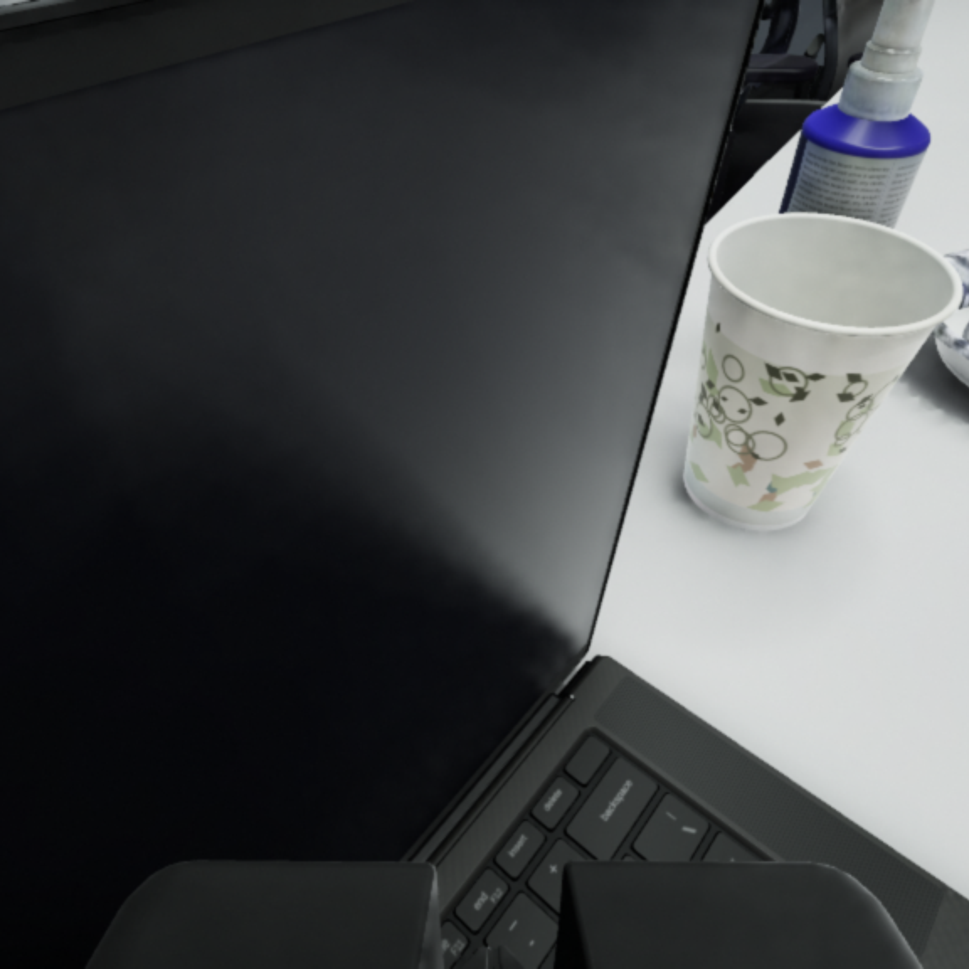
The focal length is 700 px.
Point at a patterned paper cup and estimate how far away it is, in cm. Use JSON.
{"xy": [778, 307], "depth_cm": 31.2}
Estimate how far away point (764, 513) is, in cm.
30.8
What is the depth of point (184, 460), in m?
0.068
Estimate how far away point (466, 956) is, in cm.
19.3
